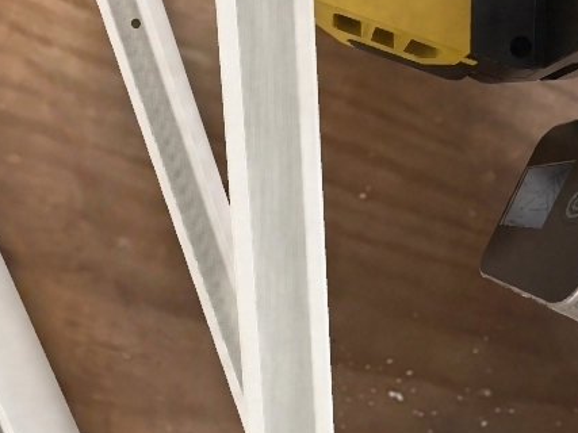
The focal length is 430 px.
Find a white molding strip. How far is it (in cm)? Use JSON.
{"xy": [289, 282], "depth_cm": 9.7}
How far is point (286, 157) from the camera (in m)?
0.09
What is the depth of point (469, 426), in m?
0.22
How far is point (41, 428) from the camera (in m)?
0.20
